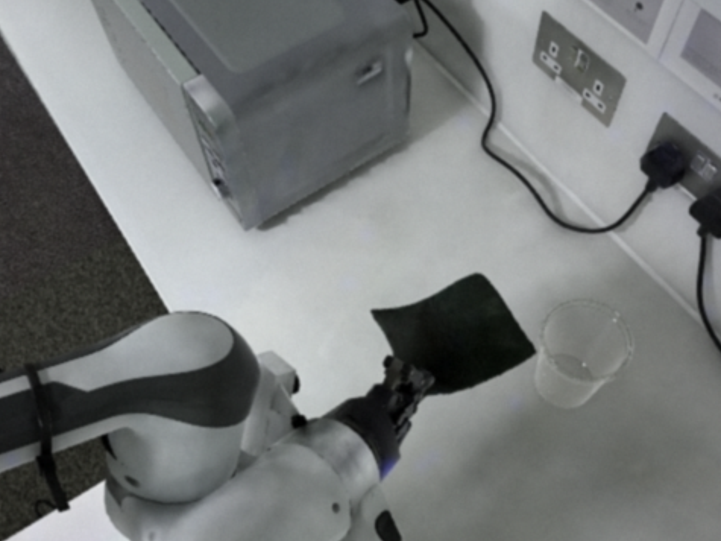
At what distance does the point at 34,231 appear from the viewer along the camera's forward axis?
217.9 centimetres

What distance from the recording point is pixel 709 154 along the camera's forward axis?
31.22 inches

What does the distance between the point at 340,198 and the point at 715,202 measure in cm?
50.8

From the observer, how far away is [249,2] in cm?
93.4

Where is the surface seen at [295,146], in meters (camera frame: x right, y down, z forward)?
(-0.086, -0.163, 0.959)

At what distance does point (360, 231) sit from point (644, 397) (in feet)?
1.438

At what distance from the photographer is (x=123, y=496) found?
1.679 ft

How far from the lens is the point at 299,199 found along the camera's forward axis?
1059 millimetres

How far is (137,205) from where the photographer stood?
3.600 ft

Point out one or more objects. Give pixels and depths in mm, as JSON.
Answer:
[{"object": "clear cup", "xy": [582, 351], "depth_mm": 924}, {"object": "double wall socket", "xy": [577, 72], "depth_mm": 911}]

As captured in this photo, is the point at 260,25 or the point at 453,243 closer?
the point at 260,25

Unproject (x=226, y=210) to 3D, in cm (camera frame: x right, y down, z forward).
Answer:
(-20.0, -9.0, 108.5)

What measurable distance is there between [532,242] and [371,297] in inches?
9.56

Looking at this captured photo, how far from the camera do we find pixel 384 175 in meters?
1.103

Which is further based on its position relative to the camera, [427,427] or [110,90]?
[110,90]

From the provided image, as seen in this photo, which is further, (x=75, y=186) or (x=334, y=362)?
(x=75, y=186)

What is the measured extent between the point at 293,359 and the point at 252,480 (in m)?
0.456

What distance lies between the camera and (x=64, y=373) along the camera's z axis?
0.455 metres
